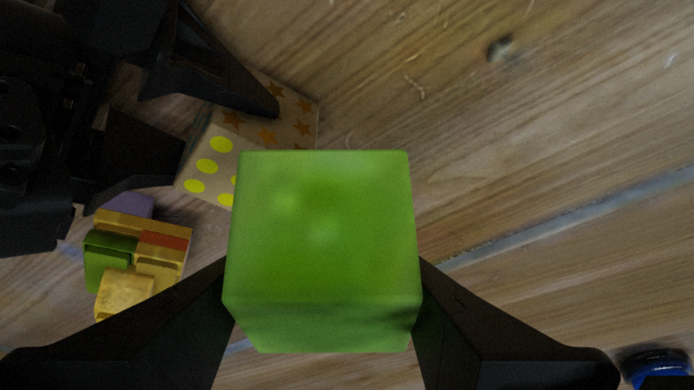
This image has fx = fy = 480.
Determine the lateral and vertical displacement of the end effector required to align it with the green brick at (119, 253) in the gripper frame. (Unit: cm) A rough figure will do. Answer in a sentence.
The gripper should go 14 centimeters to the left and 9 centimeters down.
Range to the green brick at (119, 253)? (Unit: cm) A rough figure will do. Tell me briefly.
Close to 32 centimeters.
